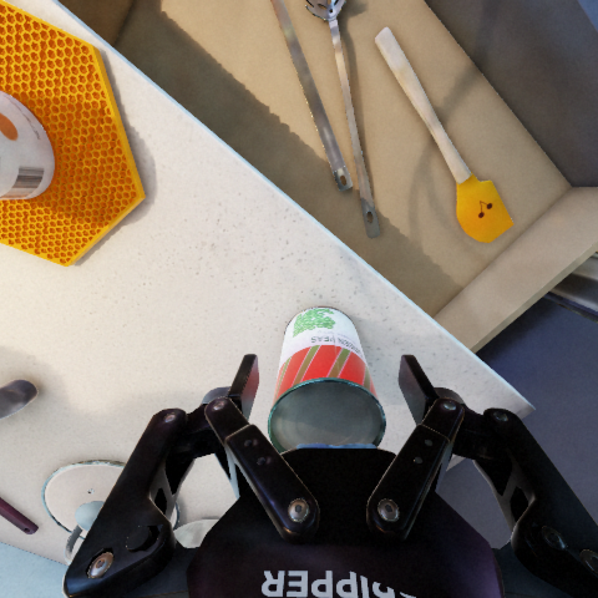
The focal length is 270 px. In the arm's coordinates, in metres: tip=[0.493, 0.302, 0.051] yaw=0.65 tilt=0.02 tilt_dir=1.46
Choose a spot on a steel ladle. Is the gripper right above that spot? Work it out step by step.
Steel ladle: pixel (324, 130)
Going straight down, the gripper lands at: (322, 301)
Offset right in the picture: about 0.008 m
Offset up in the picture: about 0.177 m
Picture right, in the arm's axes = (cos(yaw), sin(yaw)) = (cos(0.65), sin(0.65)) = (0.796, 0.605)
Picture up, in the arm's axes = (-sin(yaw), cos(yaw)) = (-0.605, 0.796)
Move = offset right * picture right + offset up * picture up = 0.008 * (0.796, 0.605) + 0.177 * (-0.605, 0.796) = (-0.101, 0.146) m
Goal = tip + move = (0.493, 0.302) + (-0.101, 0.146) = (0.392, 0.448) m
Distance to move = sqrt((-0.101)^2 + 0.146^2) = 0.178 m
Lined up (within 0.02 m)? 0.178 >= 0.02, so no
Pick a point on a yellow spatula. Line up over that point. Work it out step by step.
Yellow spatula: pixel (485, 201)
Going straight down, the gripper lands at: (322, 301)
Offset right in the picture: about 0.247 m
Offset up in the picture: about 0.086 m
Picture right, in the arm's axes = (cos(yaw), sin(yaw)) = (cos(0.65), sin(0.65)) = (0.796, 0.605)
Picture up, in the arm's axes = (-sin(yaw), cos(yaw)) = (-0.605, 0.796)
Move = offset right * picture right + offset up * picture up = 0.247 * (0.796, 0.605) + 0.086 * (-0.605, 0.796) = (0.145, 0.218) m
Goal = tip + move = (0.493, 0.302) + (0.145, 0.218) = (0.638, 0.520) m
Distance to move = sqrt(0.145^2 + 0.218^2) = 0.262 m
Lined up already (within 0.02 m)? 0.262 >= 0.02, so no
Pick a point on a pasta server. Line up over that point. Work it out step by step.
Pasta server: pixel (370, 229)
Going straight down, the gripper lands at: (322, 301)
Offset right in the picture: about 0.082 m
Offset up in the picture: about 0.045 m
Picture right, in the arm's axes = (cos(yaw), sin(yaw)) = (cos(0.65), sin(0.65)) = (0.796, 0.605)
Picture up, in the arm's axes = (-sin(yaw), cos(yaw)) = (-0.605, 0.796)
Move = offset right * picture right + offset up * picture up = 0.082 * (0.796, 0.605) + 0.045 * (-0.605, 0.796) = (0.038, 0.085) m
Goal = tip + move = (0.493, 0.302) + (0.038, 0.085) = (0.531, 0.387) m
Distance to move = sqrt(0.038^2 + 0.085^2) = 0.093 m
Lined up already (within 0.02 m)? 0.093 >= 0.02, so no
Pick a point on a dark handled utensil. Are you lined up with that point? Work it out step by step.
Dark handled utensil: pixel (1, 406)
Going straight down, the gripper lands at: (322, 301)
Offset right in the picture: about -0.326 m
Offset up in the picture: about -0.105 m
Picture right, in the arm's axes = (cos(yaw), sin(yaw)) = (cos(0.65), sin(0.65)) = (0.796, 0.605)
Picture up, in the arm's axes = (-sin(yaw), cos(yaw)) = (-0.605, 0.796)
Move = offset right * picture right + offset up * picture up = -0.326 * (0.796, 0.605) + (-0.105) * (-0.605, 0.796) = (-0.196, -0.281) m
Goal = tip + move = (0.493, 0.302) + (-0.196, -0.281) = (0.297, 0.021) m
Distance to move = sqrt((-0.196)^2 + (-0.281)^2) = 0.343 m
Lined up (within 0.02 m)? 0.343 >= 0.02, so no
